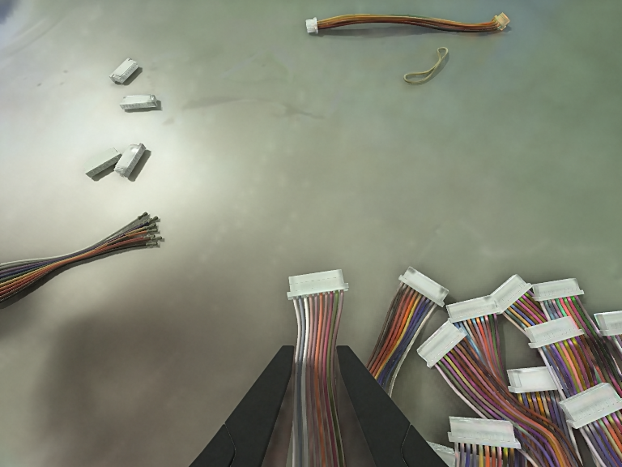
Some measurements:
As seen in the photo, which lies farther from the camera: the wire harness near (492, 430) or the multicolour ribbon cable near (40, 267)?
That would be the multicolour ribbon cable.
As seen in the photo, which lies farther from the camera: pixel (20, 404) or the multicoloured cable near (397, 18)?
That would be the multicoloured cable near (397, 18).
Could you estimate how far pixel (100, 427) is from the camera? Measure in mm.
The camera is 126 mm from pixel (100, 427).
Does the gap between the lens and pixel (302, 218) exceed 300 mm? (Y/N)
N
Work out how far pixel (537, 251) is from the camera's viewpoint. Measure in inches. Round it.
Estimated at 6 in.
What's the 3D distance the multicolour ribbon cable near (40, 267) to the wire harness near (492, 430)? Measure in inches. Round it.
Around 9 in.
